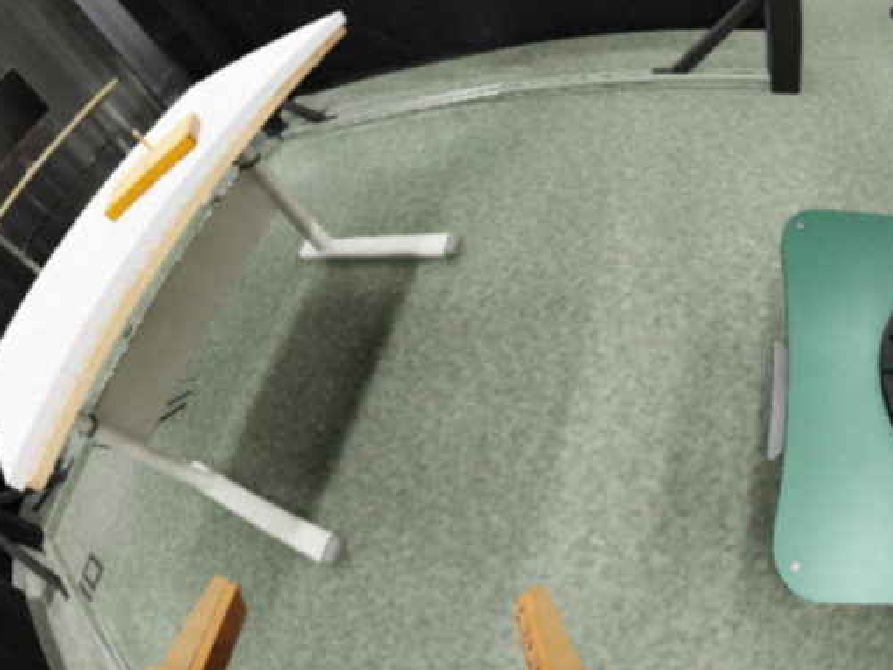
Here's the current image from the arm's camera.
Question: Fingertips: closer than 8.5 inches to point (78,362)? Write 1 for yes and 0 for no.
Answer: 0

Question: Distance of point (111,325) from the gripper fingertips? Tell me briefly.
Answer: Something like 17.0 inches.

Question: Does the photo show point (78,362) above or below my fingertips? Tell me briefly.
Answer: In the photo, point (78,362) is above the fingertips.

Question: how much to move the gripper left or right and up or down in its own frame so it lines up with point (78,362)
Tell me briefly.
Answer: Move 13.0 inches left and 1.6 inches down.

